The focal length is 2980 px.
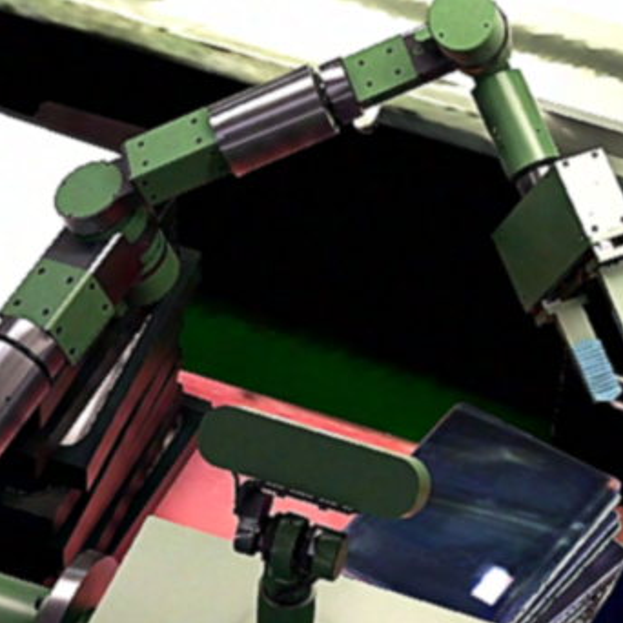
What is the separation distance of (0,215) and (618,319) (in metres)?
0.609

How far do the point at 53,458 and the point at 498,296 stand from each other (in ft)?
2.117

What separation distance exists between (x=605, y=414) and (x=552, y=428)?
150 mm

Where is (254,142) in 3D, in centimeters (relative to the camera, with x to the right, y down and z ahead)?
(-4.5, -13.2, 234.0)

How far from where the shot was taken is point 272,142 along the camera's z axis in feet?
7.683

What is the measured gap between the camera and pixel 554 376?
2.956 metres

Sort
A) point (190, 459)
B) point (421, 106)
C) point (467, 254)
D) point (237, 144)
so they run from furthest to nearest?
1. point (467, 254)
2. point (190, 459)
3. point (421, 106)
4. point (237, 144)

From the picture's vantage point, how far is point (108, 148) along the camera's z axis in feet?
8.756

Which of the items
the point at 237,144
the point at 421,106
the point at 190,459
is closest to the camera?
the point at 237,144

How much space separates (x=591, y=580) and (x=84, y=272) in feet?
1.947

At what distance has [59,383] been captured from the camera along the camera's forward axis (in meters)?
2.510

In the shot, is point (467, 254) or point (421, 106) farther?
point (467, 254)

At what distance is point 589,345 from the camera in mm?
2357

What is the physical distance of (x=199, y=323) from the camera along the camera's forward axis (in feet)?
9.789

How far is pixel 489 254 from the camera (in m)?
3.077

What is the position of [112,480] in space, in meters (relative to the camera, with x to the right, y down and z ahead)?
(-0.178, 0.151, 2.659)

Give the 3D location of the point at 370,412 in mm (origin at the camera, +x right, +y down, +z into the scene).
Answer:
(58, 99, 2907)

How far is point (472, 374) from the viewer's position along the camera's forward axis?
9.684 ft

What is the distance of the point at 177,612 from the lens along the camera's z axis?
208.7 cm

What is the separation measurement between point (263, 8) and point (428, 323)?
47.0cm

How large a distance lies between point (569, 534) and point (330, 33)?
49.3 centimetres

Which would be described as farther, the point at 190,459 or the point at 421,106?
the point at 190,459
